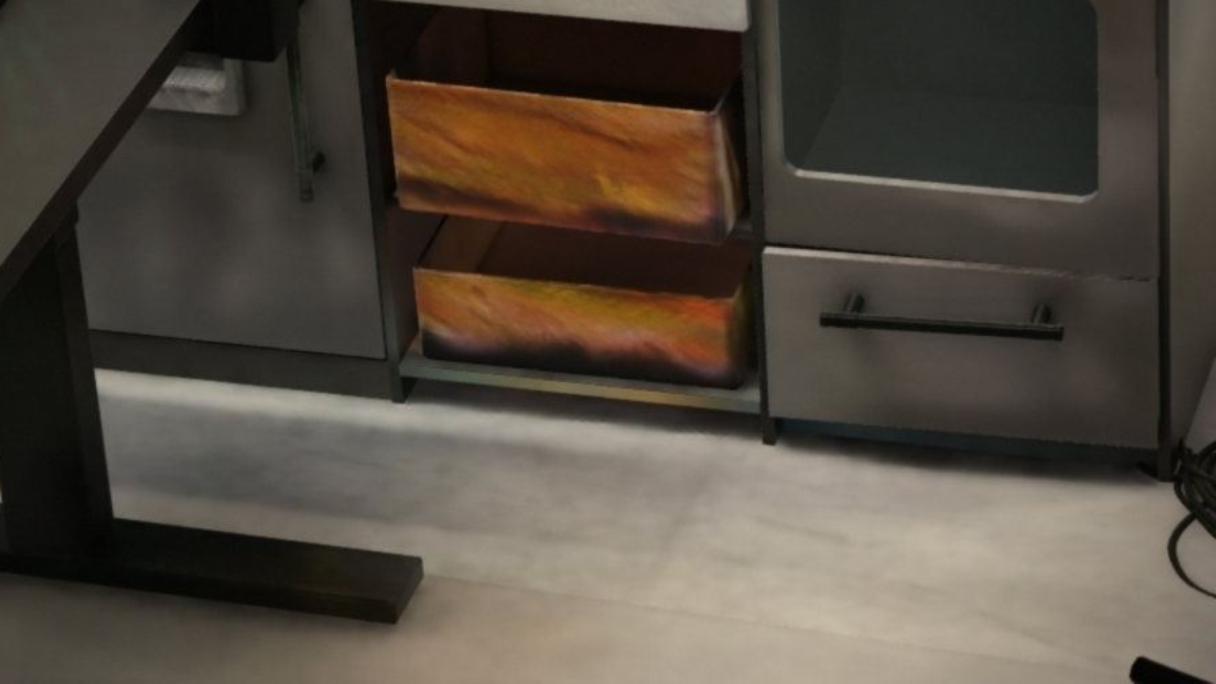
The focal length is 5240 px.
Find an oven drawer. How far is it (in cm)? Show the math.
Pixel: (1017, 340)
Edges: (765, 329), (1159, 362)
Apparent span = sqrt((1159 - 765)^2 + (362 - 329)^2) = 395 px
True span: about 33.4 cm
Depth = focal length * true span / apparent span = 5240 * 33.4 / 395 = 443.1 cm
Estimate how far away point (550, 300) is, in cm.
451.2
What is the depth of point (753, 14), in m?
4.296
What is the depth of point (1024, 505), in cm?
440.7
